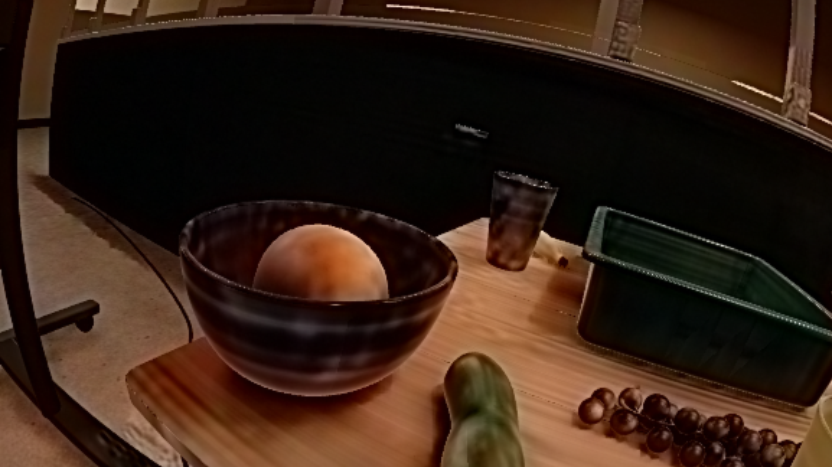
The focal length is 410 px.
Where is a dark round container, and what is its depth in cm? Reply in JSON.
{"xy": [211, 244], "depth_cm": 20.3}
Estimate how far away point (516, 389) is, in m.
0.24
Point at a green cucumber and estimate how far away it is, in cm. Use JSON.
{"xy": [486, 433], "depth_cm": 15.2}
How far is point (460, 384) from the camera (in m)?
0.19
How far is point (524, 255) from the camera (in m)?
0.45
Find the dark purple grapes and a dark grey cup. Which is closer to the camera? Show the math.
Dark purple grapes: pixel (773, 460), depth: about 16.0 cm
Dark grey cup: pixel (518, 208), depth: about 42.5 cm
Comparison: 16.0 < 42.5
Closer to the camera: dark purple grapes
